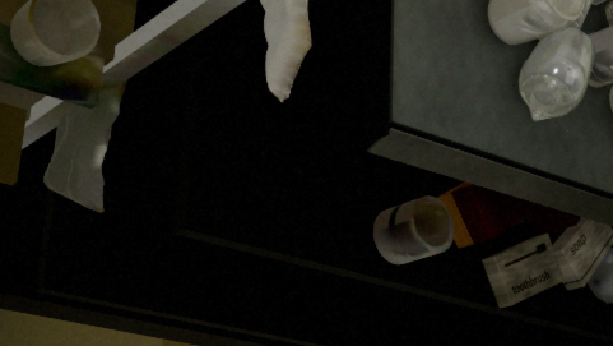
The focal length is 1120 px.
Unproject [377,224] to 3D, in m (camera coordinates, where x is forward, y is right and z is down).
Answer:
(1.676, 0.107, 0.076)

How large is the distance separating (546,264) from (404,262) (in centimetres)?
30.5

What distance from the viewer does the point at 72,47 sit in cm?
139.5

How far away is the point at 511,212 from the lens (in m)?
1.762

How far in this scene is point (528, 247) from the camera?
183.8cm

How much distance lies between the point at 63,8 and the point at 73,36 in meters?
0.037

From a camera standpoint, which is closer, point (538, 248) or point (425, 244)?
point (425, 244)

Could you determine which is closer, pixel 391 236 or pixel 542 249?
pixel 391 236

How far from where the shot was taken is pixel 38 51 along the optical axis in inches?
52.23

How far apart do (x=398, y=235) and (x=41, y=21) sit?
1.950ft

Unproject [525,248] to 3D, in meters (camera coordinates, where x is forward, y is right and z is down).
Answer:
(1.833, 0.359, 0.123)

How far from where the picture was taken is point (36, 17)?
1383 mm

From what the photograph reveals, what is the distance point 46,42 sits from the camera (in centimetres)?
138.7

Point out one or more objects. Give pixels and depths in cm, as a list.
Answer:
- small white pot [56,27]: 139.8 cm
- clear tub [570,59]: 120.1 cm
- white box [518,264]: 181.1 cm

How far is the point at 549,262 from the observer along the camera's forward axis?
6.107 feet

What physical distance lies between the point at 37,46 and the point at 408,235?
0.604 meters

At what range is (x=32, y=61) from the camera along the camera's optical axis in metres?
1.369

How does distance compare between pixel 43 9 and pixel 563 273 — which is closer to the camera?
pixel 43 9
